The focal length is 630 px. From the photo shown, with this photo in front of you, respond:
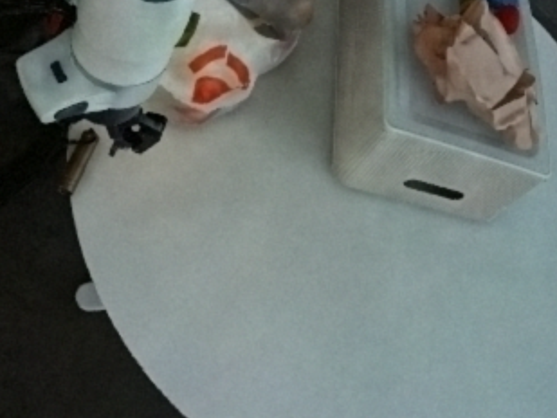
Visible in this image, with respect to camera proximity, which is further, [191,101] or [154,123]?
[191,101]

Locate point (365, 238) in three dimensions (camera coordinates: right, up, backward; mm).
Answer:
(123, -40, -895)

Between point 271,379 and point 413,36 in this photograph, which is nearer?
point 271,379

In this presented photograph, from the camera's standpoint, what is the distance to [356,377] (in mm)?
823

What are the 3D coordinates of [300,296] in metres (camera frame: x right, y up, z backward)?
(0.030, -0.115, -0.838)

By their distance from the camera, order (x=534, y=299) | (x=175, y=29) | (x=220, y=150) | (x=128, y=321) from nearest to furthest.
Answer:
(x=175, y=29), (x=128, y=321), (x=220, y=150), (x=534, y=299)

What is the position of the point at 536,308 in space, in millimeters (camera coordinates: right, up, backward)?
(415, -146, -947)

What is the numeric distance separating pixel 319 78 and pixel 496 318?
0.448 m

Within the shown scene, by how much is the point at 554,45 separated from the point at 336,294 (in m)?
0.724

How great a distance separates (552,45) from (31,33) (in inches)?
49.77

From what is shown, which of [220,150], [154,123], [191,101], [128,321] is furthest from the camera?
[220,150]

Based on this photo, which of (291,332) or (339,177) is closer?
(291,332)

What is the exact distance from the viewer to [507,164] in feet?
2.669

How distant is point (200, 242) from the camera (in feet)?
2.701

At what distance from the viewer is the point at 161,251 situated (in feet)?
2.636

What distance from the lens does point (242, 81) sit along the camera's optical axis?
85.2 centimetres

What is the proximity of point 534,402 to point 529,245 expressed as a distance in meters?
0.245

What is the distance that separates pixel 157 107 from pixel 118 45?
0.384 m

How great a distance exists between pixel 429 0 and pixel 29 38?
3.721 ft

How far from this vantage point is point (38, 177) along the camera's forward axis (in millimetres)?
1546

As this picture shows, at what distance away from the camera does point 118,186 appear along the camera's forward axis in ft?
2.679

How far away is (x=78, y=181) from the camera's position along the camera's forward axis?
0.786 metres

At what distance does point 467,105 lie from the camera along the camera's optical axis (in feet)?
2.647
